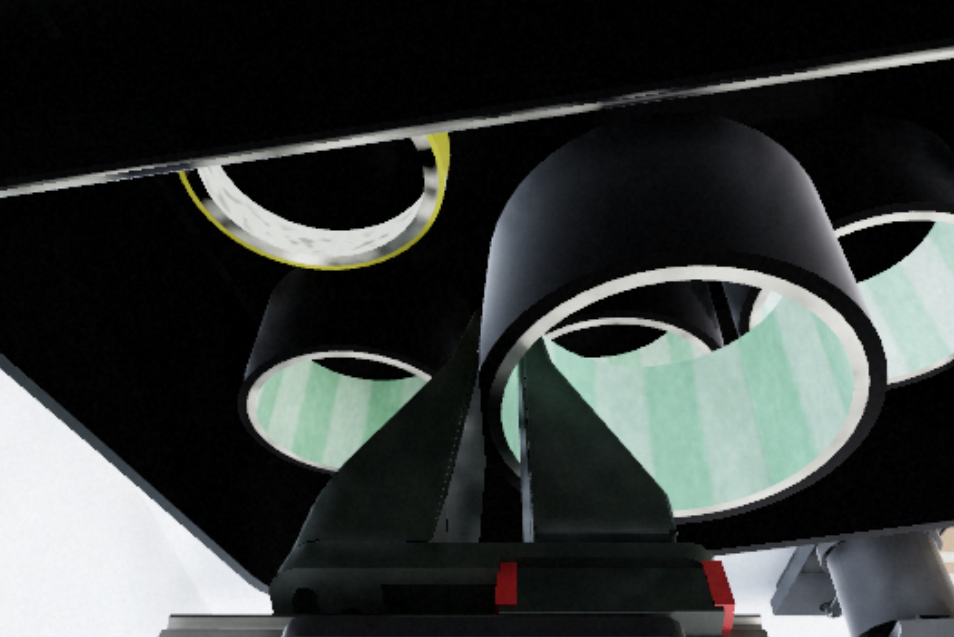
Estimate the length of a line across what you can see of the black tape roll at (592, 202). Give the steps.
Physical size ≈ 9.8 cm
Opposite edges: (683, 112), (683, 524)
Apparent size = 524 - 112 = 412 px
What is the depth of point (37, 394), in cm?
20.9
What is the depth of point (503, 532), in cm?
29.7
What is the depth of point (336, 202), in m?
0.267
